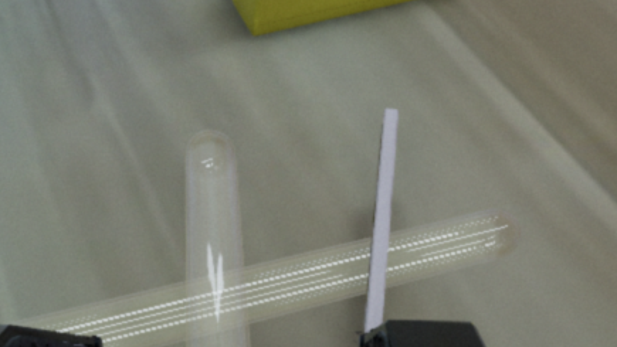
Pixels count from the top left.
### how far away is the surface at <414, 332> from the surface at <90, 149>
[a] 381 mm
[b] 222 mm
[b] 222 mm

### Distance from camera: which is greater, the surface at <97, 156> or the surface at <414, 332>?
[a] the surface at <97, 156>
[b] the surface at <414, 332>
[a] the surface at <97, 156>

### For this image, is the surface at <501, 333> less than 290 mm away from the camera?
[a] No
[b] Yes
[b] Yes

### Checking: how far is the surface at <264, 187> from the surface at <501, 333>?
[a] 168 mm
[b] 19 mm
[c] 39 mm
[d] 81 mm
[d] 81 mm

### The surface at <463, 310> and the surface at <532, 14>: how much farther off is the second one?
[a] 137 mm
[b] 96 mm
[b] 96 mm

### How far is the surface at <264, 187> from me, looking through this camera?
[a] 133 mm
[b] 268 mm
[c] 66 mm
[b] 268 mm

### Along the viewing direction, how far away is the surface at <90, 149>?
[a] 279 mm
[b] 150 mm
[a] 279 mm

